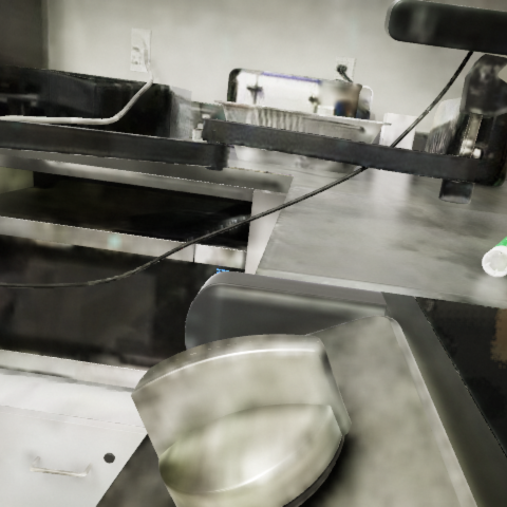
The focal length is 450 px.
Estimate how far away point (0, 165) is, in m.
0.74
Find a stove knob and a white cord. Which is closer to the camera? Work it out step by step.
Stove knob: at (268, 400), depth ≈ 11.8 cm
White cord: at (50, 118), depth ≈ 72.5 cm
Compare the depths: 11.8 < 72.5
Answer: stove knob
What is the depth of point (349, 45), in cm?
121.6
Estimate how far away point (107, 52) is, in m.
1.25
